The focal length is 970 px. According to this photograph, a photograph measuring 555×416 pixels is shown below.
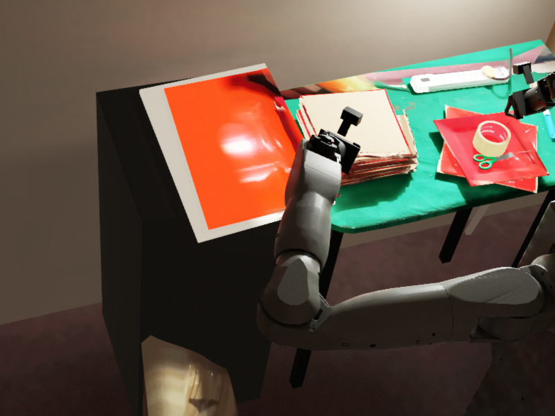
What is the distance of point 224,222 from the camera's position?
2.30 metres

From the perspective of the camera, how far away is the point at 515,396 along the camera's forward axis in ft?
7.01

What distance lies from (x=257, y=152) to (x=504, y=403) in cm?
85.7

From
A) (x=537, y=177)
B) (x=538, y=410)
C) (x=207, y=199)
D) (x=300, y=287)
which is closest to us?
(x=300, y=287)

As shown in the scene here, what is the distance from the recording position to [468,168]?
2.54 meters

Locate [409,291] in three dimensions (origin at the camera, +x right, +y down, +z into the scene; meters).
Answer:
(0.243, 0.154, 1.783)

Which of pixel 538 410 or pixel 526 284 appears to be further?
pixel 538 410

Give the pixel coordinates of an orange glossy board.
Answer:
(225, 145)

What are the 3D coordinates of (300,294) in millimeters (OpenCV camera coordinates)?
(42, 156, 1745)

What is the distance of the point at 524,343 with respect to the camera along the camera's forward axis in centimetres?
206.4

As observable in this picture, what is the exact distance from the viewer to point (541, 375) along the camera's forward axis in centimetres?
201.7

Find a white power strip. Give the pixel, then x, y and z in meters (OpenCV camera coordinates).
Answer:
(440, 81), at (0.463, -0.359, 2.755)

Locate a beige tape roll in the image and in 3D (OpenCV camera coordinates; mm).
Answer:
(497,129), at (597, -213, 2622)

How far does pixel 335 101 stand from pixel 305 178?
2.172 feet

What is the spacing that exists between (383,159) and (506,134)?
1.258 feet

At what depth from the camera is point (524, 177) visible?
253.9 cm

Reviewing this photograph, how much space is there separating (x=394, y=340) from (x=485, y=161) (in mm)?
948

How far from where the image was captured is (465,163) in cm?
255.1

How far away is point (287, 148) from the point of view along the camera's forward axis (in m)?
2.48

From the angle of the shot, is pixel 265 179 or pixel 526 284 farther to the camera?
pixel 265 179
